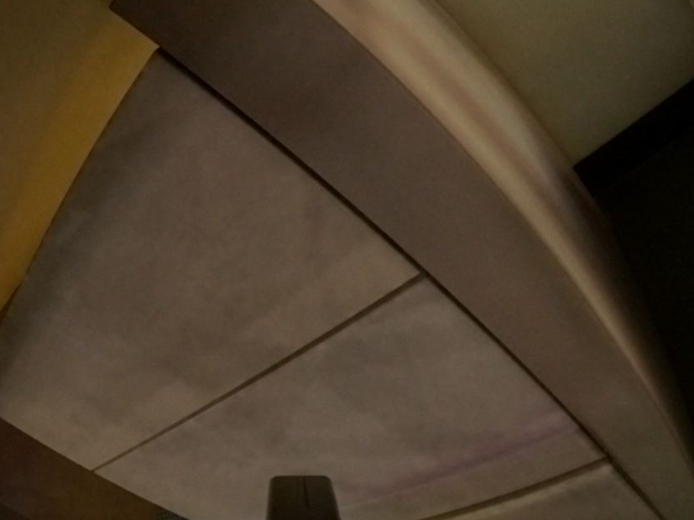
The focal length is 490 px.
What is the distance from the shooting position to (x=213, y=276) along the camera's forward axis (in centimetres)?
21.9

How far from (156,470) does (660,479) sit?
42.4 cm

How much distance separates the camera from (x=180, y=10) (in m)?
0.14

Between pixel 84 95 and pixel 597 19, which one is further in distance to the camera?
pixel 597 19

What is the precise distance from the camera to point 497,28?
771 mm

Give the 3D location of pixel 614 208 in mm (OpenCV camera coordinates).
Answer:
(541, -106, 892)

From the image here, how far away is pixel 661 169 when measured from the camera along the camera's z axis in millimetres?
840

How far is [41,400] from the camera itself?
1.055 feet

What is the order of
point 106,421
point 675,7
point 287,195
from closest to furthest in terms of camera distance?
point 287,195 < point 106,421 < point 675,7

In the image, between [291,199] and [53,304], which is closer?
[291,199]

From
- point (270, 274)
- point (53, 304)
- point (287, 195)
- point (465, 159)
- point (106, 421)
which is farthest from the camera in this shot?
point (106, 421)

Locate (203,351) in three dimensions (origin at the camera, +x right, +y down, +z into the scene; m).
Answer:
(-0.077, 0.049, 0.255)

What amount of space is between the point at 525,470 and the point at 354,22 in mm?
309

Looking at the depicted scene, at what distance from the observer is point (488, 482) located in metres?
0.33

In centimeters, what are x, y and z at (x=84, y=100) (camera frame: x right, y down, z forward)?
(-12.2, -7.8, 20.1)

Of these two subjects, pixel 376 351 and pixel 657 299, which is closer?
pixel 376 351

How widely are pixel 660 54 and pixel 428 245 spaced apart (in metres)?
0.88

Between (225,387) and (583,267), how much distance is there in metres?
0.21

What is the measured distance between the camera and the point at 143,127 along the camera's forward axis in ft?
0.56

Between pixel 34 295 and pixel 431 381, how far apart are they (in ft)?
0.75

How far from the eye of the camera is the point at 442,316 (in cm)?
22.4

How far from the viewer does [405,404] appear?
27.1 cm

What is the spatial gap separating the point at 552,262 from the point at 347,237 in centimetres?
8.6
